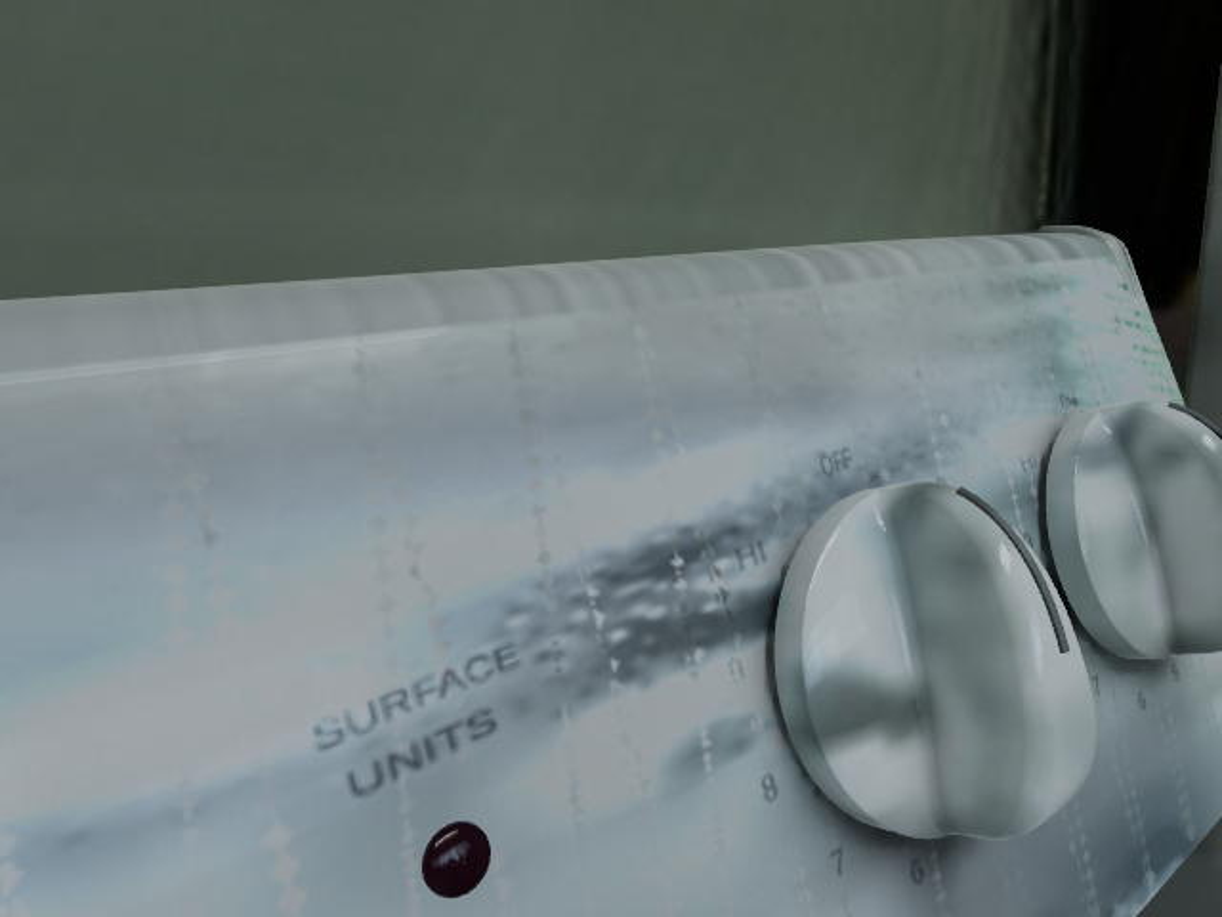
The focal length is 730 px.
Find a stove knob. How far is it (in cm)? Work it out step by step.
Location: (986, 736)
Opposite edges: (893, 485), (963, 834)
Size in the image = sqrt((963 - 893)^2 + (834 - 485)^2) = 356 px
Physical size: about 4.8 cm
Depth = focal length * physical size / size in the image = 730 * 4.8 / 356 = 9.8 cm
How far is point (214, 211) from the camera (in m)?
0.20
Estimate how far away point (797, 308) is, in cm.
11.9
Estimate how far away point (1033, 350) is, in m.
0.15
